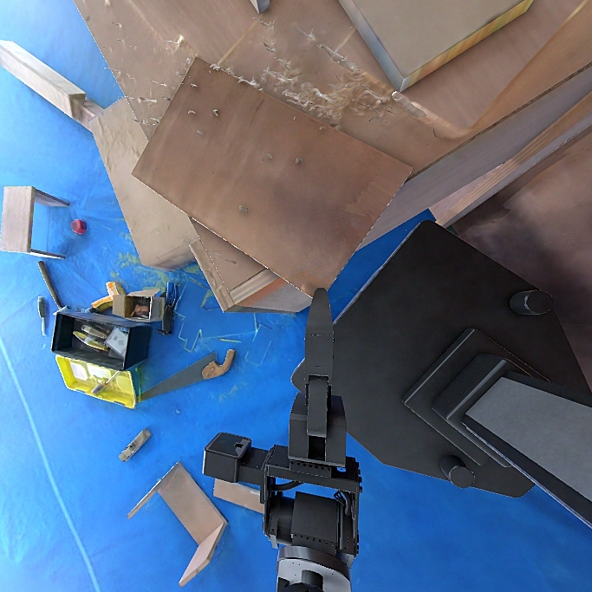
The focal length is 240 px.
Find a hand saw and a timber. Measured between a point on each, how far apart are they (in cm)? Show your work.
Hand saw: pixel (194, 372), depth ≈ 107.6 cm
Timber: pixel (74, 95), depth ≈ 112.9 cm
Offset in the image plane ≈ 143.7 cm
Depth offset = 112.9 - 107.6 = 5.3 cm
Total distance = sqrt(offset in the image plane^2 + depth offset^2) = sqrt(143.7^2 + 5.3^2) = 143.8 cm
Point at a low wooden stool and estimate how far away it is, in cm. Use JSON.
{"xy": [16, 241], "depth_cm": 109.6}
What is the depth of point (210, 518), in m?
1.052
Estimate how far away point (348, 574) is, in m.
0.219
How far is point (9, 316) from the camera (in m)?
1.328
